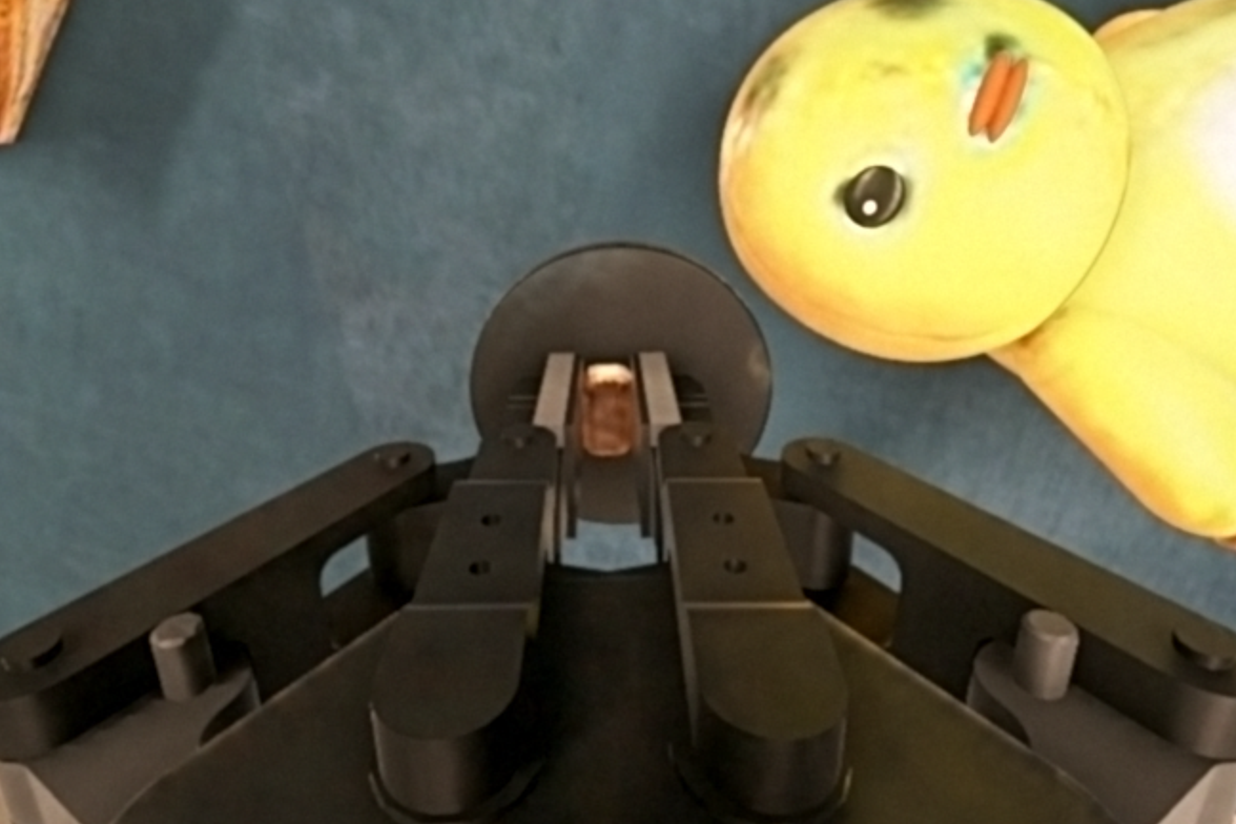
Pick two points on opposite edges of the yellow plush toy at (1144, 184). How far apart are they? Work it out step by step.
Real span ≈ 12.3 cm
Edge pixels: (1144, 11), (1144, 505)
Span in pixels = 505 - 11 = 494 px
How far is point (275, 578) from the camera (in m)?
0.092
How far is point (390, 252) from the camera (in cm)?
25.9
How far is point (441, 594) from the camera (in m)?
0.076
